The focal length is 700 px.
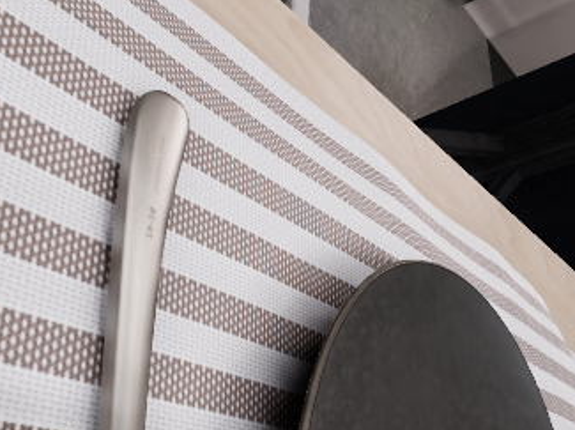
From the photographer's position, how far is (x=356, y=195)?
281 mm

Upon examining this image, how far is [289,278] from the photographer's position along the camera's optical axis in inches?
8.83

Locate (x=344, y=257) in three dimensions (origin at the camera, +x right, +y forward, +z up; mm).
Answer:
(20, 254, -16)

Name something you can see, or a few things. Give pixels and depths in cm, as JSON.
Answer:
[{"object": "silver table knife", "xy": [126, 425], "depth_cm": 14.8}]

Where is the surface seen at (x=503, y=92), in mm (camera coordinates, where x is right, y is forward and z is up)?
(449, 1521, 249)

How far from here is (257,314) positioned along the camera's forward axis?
20.6 centimetres

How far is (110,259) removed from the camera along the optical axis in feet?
0.549

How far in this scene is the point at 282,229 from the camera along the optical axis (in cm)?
22.8

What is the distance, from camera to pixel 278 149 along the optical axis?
24.2 cm

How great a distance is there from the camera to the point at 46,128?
0.536 feet

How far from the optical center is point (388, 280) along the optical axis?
22.9cm
